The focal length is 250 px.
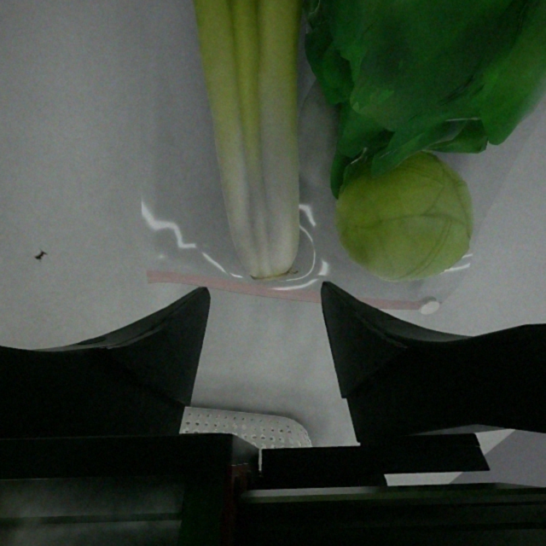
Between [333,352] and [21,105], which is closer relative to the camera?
[333,352]

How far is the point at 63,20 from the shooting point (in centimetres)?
15.1

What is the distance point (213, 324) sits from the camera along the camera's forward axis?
0.874ft

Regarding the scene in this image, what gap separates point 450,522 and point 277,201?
0.15m

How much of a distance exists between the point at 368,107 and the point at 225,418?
37.1 cm

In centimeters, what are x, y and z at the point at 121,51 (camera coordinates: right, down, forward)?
(-9.6, -14.1, 15.9)

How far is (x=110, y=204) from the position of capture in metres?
0.20

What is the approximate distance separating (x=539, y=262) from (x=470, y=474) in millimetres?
437

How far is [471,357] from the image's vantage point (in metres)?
0.04

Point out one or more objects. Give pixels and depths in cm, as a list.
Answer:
- round light green vegetable [372, 228]: 14.3 cm

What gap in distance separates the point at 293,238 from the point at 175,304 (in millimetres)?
93

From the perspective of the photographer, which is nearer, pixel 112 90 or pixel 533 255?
pixel 112 90

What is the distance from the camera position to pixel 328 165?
193 mm

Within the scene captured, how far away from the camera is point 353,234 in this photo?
0.15 meters

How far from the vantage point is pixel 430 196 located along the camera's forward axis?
134mm

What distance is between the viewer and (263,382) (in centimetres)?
31.3

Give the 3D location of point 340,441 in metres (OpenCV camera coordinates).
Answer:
(0.104, 0.257, 0.381)

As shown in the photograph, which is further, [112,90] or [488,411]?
[112,90]
